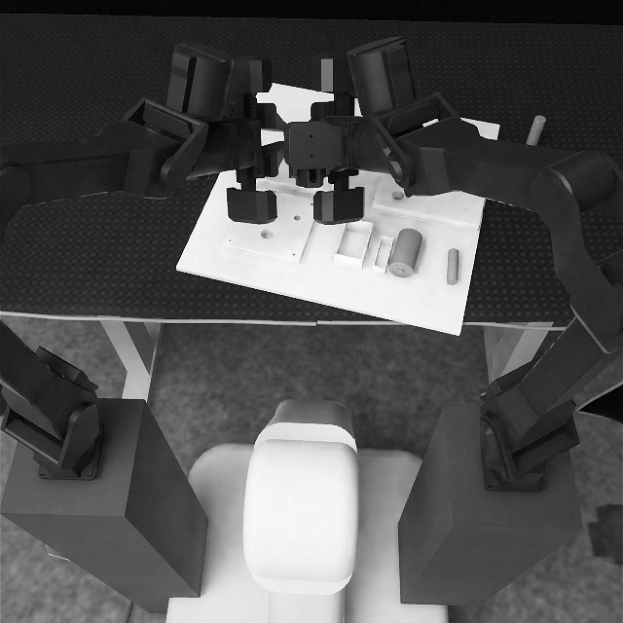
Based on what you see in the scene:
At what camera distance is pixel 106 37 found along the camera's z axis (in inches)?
46.09

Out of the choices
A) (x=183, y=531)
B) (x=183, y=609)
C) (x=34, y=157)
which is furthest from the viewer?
(x=183, y=609)

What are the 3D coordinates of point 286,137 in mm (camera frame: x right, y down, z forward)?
(-26, -185, 720)

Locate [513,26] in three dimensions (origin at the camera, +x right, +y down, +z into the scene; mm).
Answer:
(350, -494, 1174)

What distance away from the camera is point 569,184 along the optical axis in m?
0.453

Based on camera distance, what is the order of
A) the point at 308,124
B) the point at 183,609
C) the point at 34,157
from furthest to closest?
1. the point at 183,609
2. the point at 308,124
3. the point at 34,157

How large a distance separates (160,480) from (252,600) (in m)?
0.441

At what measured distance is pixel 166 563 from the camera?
0.958 meters

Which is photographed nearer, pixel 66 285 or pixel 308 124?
pixel 308 124

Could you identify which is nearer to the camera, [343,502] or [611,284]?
[611,284]

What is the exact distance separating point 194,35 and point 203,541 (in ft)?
2.968

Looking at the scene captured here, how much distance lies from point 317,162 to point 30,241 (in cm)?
45.7

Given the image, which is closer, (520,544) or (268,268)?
(520,544)

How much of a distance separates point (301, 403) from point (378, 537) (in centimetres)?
37.6

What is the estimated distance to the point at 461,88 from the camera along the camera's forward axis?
3.594 feet

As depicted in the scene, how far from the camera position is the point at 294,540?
2.381 ft

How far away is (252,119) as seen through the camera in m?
0.769

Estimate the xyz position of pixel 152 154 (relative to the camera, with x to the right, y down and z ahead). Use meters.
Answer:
(-0.142, -0.140, 0.605)

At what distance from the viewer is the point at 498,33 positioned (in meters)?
1.166

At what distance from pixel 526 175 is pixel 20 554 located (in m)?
1.419

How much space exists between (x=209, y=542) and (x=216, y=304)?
0.590 meters

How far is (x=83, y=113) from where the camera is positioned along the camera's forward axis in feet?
3.520

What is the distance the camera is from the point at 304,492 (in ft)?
2.408
